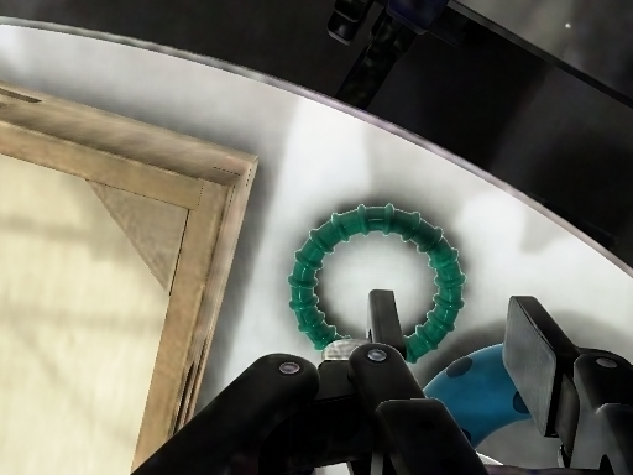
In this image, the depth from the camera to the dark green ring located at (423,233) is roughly 0.197m.
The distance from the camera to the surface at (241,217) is 0.202m.
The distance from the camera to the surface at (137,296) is 0.219m.
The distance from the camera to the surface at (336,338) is 0.213m.
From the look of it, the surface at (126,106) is 0.201m from the camera.
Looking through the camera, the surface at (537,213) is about 0.204m away.
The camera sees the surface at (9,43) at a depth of 0.197m.
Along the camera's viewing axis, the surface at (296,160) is 0.203m out.
